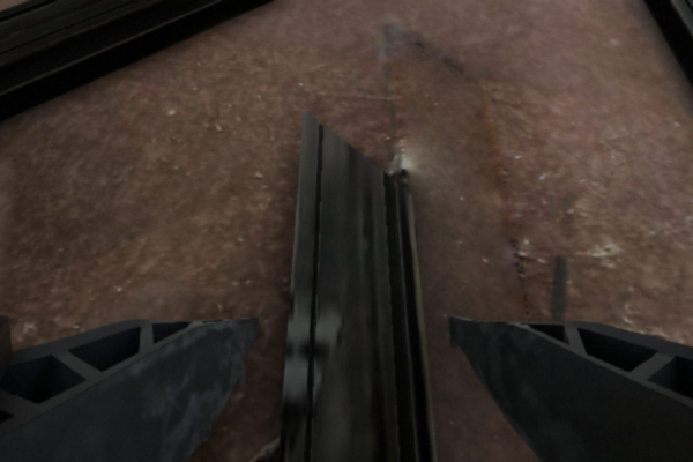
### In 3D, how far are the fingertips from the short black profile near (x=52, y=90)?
215mm from the fingertips.

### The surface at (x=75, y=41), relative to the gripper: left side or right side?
My answer: left.

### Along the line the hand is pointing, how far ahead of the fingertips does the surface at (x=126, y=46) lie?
Something like 74mm.

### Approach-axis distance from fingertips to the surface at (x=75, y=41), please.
Still 58mm.

